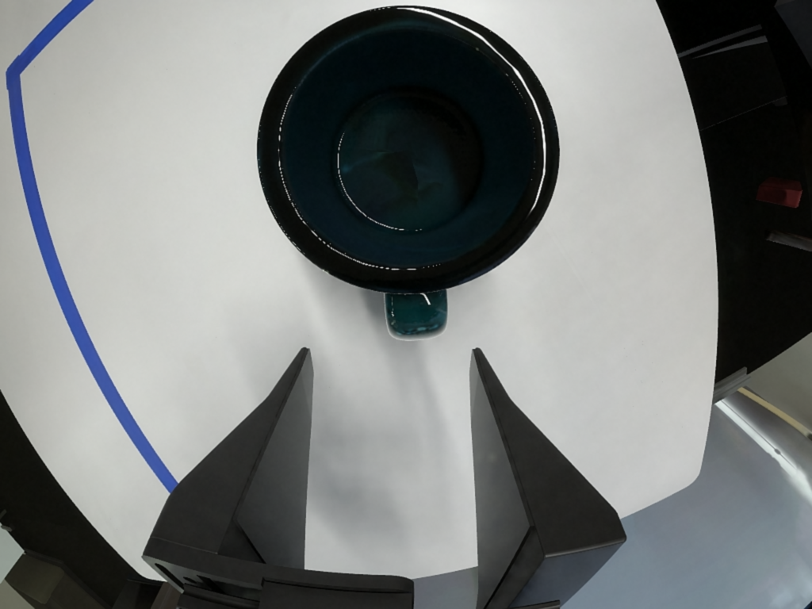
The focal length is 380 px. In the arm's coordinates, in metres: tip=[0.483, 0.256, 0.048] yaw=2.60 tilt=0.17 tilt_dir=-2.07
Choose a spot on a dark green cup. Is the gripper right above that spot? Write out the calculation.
Dark green cup: at (381, 128)
Spot straight below the gripper: (393, 335)
Error right in the picture ~ -0.009 m
Error up in the picture ~ 0.092 m
Picture right, in the arm's axes = (cos(yaw), sin(yaw)) = (cos(2.60), sin(2.60)) = (-0.857, 0.516)
Picture up, in the arm's axes = (-sin(yaw), cos(yaw)) = (-0.516, -0.857)
Move = error right * picture right + error up * picture up = -0.009 * (-0.857, 0.516) + 0.092 * (-0.516, -0.857) = (-0.040, -0.083) m
Target = tip + move = (0.483, 0.256) + (-0.040, -0.083) = (0.443, 0.173) m
Length of the move = sqrt((-0.040)**2 + (-0.083)**2) = 0.092 m
Lined up (within 0.02 m)? 0.092 >= 0.02, so no
